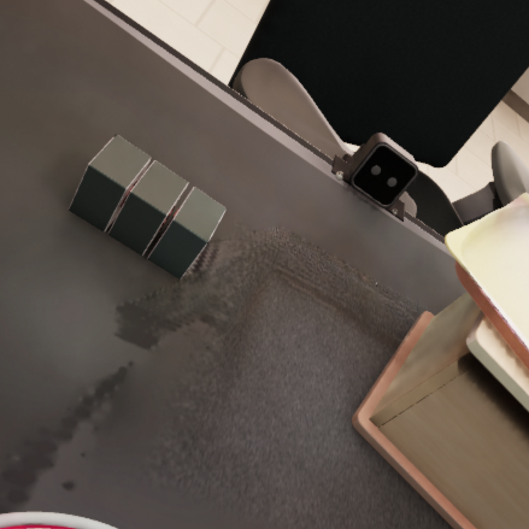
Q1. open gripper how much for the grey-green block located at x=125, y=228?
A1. About 0.9 in, judging by the image.

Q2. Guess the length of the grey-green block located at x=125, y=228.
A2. Around 2.0 in, longest side.

